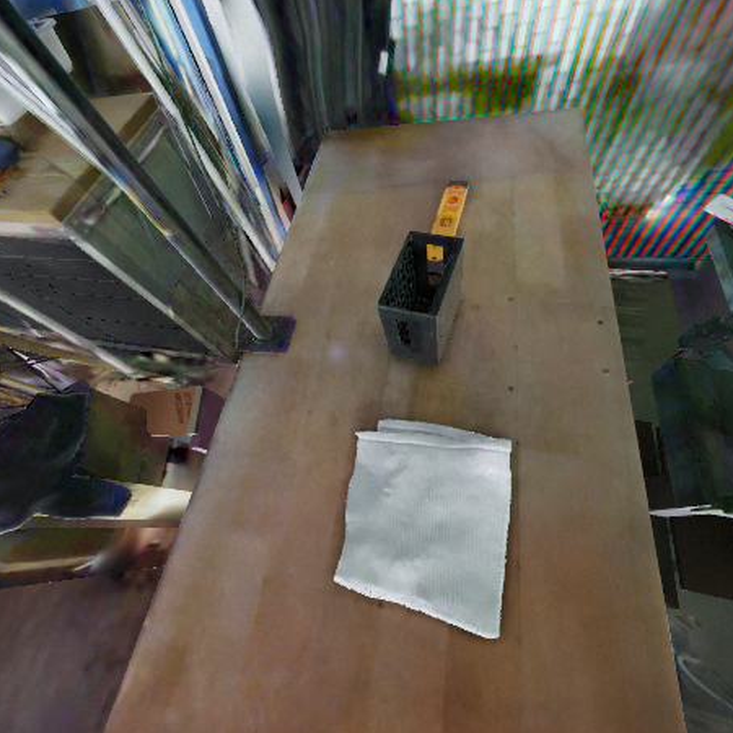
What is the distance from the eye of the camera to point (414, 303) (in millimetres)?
570

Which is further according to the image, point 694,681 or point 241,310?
point 694,681

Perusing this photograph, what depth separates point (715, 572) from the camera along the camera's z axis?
894mm

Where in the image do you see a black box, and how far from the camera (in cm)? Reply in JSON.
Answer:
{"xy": [401, 313], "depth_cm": 42.1}

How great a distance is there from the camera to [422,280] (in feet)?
1.822

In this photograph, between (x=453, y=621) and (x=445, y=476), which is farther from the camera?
(x=445, y=476)

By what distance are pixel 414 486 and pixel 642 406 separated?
123.0 centimetres

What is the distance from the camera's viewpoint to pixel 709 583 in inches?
34.95

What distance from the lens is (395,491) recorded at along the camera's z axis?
0.443m

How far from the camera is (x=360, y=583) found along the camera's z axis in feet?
1.316

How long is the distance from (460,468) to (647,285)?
153.7 centimetres

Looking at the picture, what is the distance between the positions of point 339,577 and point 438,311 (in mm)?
335

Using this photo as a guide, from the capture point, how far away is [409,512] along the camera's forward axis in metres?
0.430

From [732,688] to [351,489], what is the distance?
127.7 cm

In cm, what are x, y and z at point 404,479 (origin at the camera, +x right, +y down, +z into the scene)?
(5.2, 14.7, 44.7)

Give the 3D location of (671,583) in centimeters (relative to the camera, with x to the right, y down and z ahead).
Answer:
(83.6, 59.1, 91.9)

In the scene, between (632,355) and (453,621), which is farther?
(632,355)

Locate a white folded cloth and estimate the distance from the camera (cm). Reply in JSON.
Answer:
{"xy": [443, 507], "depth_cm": 42.5}

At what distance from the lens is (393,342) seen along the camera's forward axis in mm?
504
